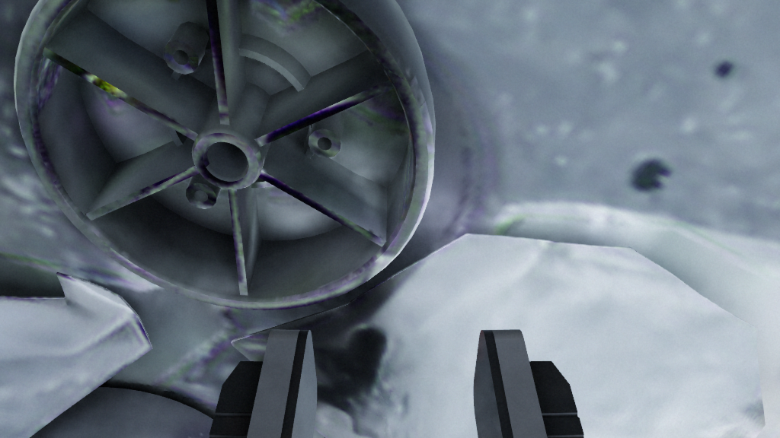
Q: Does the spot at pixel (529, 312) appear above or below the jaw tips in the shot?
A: In the shot, the spot at pixel (529, 312) is above the jaw tips.
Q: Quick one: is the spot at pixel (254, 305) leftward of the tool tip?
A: yes
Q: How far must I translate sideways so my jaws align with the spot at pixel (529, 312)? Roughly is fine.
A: Just about 4cm right.
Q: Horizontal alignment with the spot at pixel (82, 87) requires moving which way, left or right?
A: Easy: left.
